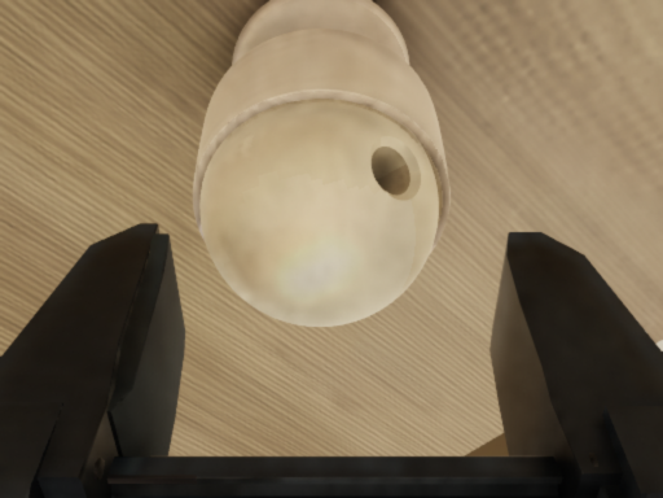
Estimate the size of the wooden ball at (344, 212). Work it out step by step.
Physical size ≈ 4.0 cm
Edges: (201, 212), (438, 212)
Size in the image = 438 − 201 = 237 px
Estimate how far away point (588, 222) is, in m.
0.210
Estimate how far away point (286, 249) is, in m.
0.116
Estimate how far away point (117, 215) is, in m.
0.206
